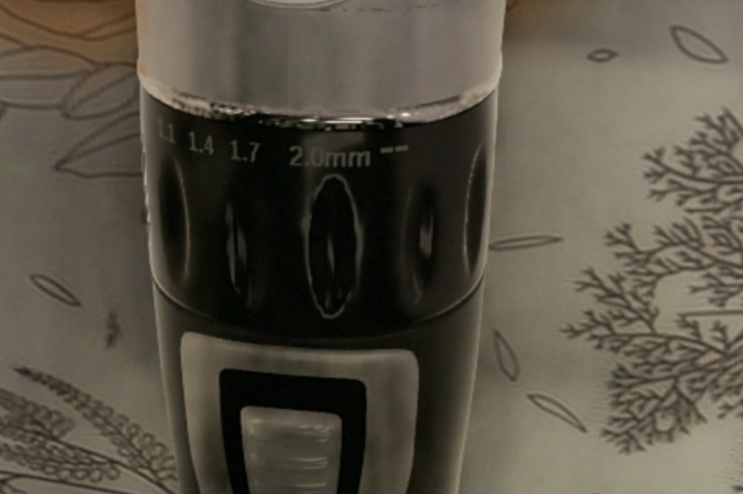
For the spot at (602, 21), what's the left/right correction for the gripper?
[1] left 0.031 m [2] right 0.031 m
2
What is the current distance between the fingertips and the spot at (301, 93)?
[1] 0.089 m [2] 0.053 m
2
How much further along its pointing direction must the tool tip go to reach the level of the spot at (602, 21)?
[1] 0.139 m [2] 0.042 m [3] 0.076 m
2
